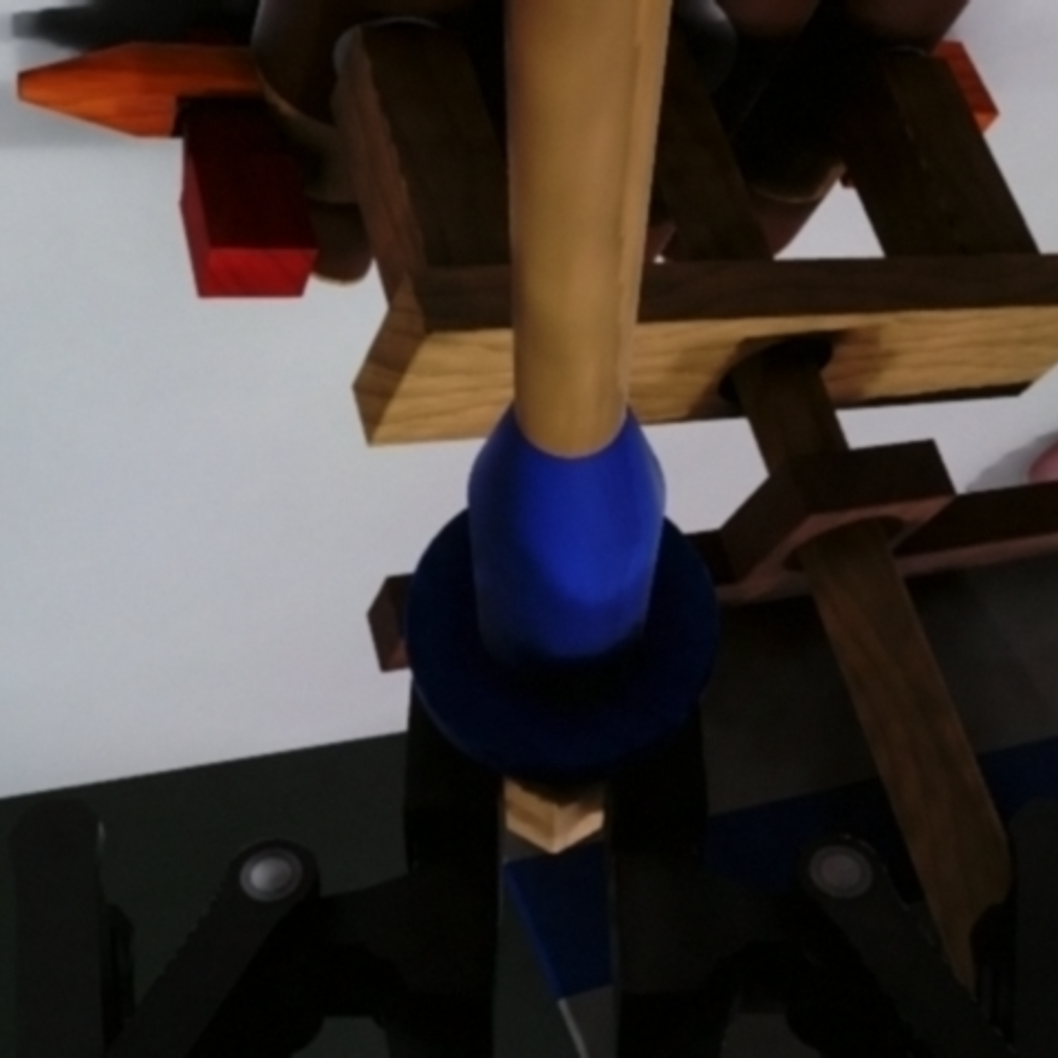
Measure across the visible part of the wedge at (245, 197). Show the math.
Real size ≈ 1.9 cm
Opposite edges: (180, 197), (306, 197)
Size in the image = 306 − 180 = 126 px
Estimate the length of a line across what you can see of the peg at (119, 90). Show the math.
Real size ≈ 3.6 cm
Opposite edges: (17, 90), (262, 90)
Size in the image = 262 − 17 = 245 px
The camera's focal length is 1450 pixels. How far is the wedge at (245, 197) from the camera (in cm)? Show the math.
Depth = focal length × real size / size in the image = 1450 × 1.9 / 126 = 21.9 cm
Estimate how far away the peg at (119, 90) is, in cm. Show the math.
Depth = focal length × real size / size in the image = 1450 × 3.6 / 245 = 21.3 cm
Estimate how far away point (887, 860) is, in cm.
20.4
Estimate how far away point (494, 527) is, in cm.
8.4
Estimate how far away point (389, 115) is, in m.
0.196
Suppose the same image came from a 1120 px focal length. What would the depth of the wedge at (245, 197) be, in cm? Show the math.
Depth = focal length × real size / size in the image = 1120 × 1.9 / 126 = 16.9 cm
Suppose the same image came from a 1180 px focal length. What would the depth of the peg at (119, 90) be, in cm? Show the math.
Depth = focal length × real size / size in the image = 1180 × 3.6 / 245 = 17.3 cm
